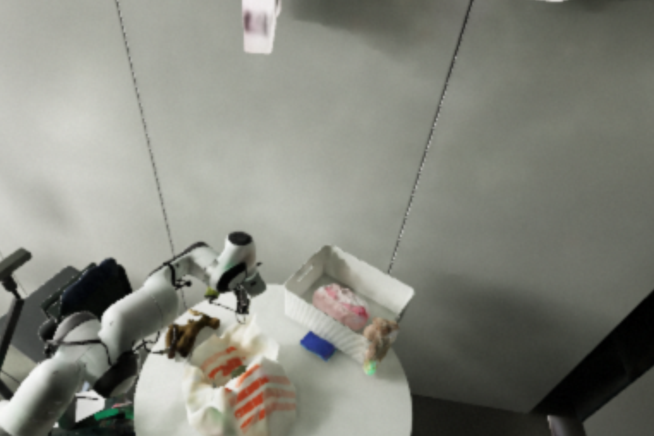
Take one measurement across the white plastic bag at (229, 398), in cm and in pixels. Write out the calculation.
Real span ≈ 33.2 cm
Opposite edges: (188, 419), (284, 371)
Span in the image = sqrt((284 - 188)^2 + (419 - 371)^2) = 107 px
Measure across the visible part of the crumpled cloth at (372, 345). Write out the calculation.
Real span ≈ 17.9 cm
Opposite edges: (362, 366), (387, 320)
Span in the image = sqrt((387 - 362)^2 + (366 - 320)^2) = 52 px
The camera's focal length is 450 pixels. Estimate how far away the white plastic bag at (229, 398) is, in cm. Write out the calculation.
Distance = focal length * real span / span in the image = 450 * 33.2 / 107 = 139.6 cm
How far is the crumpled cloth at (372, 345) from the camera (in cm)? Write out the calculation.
Distance = focal length * real span / span in the image = 450 * 17.9 / 52 = 154.9 cm
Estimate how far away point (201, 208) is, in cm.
186.7
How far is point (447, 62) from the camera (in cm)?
127.1
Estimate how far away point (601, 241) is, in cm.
161.3
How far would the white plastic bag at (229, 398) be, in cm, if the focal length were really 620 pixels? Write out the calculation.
Distance = focal length * real span / span in the image = 620 * 33.2 / 107 = 192.4 cm
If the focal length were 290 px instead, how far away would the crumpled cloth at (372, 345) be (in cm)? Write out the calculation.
Distance = focal length * real span / span in the image = 290 * 17.9 / 52 = 99.8 cm
